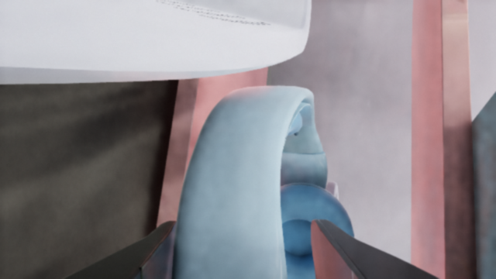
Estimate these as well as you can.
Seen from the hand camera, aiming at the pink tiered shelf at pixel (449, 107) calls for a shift up.
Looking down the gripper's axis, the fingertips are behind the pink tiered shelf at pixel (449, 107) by 6.5 centimeters.
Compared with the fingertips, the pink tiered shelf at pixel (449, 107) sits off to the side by 11.4 centimeters right.
